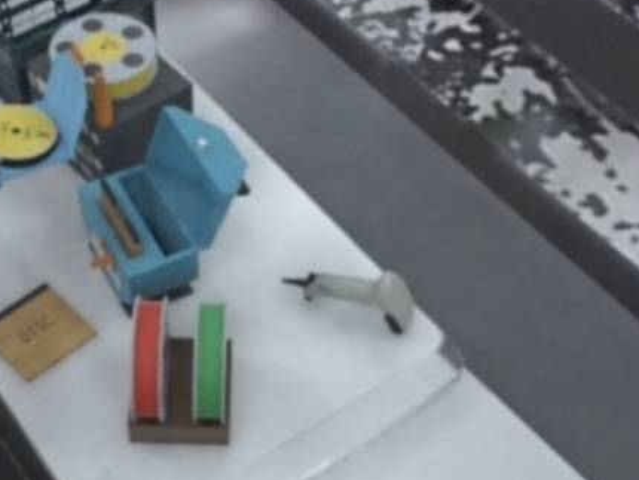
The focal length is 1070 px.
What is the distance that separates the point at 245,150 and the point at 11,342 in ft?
1.78

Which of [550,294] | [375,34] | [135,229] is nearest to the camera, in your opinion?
[135,229]

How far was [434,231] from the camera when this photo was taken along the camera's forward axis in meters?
2.78

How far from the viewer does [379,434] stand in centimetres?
155.3

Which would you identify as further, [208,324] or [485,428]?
[485,428]

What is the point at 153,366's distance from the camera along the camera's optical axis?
1.36m

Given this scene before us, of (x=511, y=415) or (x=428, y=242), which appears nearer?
(x=511, y=415)

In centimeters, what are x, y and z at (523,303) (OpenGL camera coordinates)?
(49.5, -15.7, -264.6)

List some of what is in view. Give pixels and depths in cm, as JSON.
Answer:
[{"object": "red reel", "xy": [146, 360], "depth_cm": 135.6}, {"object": "disc sleeve", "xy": [14, 332], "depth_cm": 155.3}, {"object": "case", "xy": [199, 176], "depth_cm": 164.3}]

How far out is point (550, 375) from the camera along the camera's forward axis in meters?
2.52

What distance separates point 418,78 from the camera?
124.20 inches

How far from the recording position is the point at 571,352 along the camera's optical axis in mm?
2562

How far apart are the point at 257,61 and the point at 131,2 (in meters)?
1.30

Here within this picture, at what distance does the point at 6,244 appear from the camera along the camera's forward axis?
5.481 feet

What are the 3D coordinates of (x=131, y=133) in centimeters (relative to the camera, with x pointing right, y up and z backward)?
(-29.6, 16.9, -167.2)

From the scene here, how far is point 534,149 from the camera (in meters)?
3.00

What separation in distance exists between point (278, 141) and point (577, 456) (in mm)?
1152

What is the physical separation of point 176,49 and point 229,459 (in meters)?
1.93
